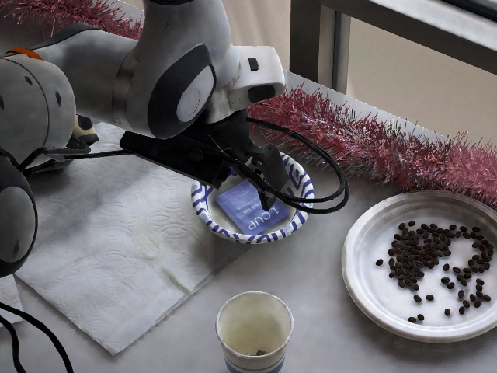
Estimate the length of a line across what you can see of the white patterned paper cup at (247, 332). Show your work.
Physical span ~ 8.6 cm
Edges: (215, 332), (292, 332)
Apparent span = 292 - 215 = 77 px
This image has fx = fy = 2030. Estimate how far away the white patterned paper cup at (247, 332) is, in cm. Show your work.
Depth = focal length * physical span / apparent span = 2030 * 8.6 / 77 = 226.7 cm
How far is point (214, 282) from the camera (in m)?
2.44
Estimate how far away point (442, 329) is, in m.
2.38
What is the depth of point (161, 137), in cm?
215.6
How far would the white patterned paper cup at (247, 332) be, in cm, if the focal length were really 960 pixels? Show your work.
Depth = focal length * physical span / apparent span = 960 * 8.6 / 77 = 107.2 cm
